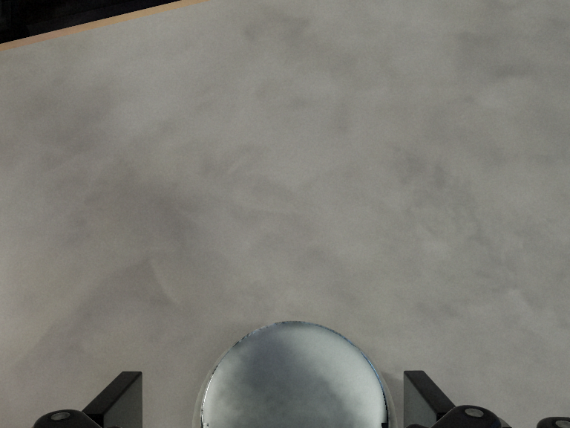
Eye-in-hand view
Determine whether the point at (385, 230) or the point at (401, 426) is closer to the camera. The closer one is the point at (401, 426).
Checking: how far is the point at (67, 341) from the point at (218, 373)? That's roughly 108 mm.
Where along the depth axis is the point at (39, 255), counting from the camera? About 262 mm.
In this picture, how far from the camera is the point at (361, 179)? 283 mm.
